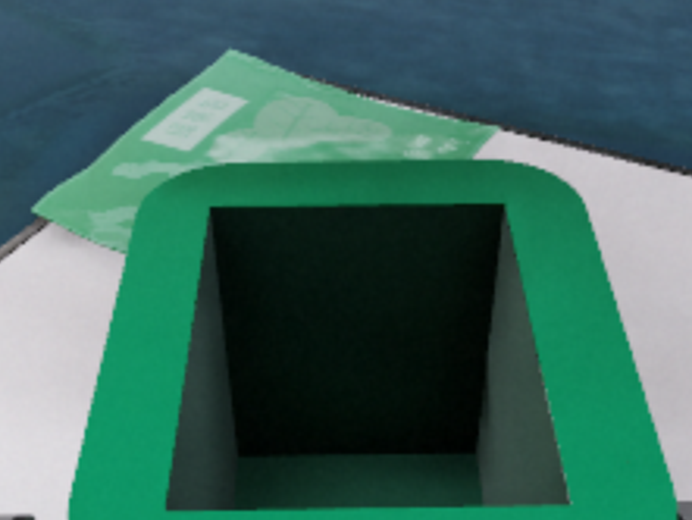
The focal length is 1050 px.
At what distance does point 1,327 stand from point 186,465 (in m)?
0.119

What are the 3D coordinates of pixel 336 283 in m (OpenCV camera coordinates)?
(-0.001, 0.004, 0.170)

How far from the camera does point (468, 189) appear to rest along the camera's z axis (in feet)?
0.540

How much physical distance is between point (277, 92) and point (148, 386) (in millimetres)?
191

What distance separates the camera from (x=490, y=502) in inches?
6.91

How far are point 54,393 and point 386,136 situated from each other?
12.1 cm

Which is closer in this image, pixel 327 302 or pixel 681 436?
pixel 327 302

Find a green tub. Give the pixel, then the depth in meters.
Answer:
(339, 446), 0.192 meters

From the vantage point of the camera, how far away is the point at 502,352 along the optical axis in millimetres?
163

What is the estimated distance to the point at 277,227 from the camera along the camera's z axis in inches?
6.44

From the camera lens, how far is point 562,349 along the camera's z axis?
13.4 centimetres

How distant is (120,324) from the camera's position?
13.9 centimetres

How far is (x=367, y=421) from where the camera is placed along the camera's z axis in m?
0.188

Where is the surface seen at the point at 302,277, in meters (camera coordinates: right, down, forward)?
(-0.007, 0.003, 0.169)

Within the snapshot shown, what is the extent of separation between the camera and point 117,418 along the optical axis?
12.4cm
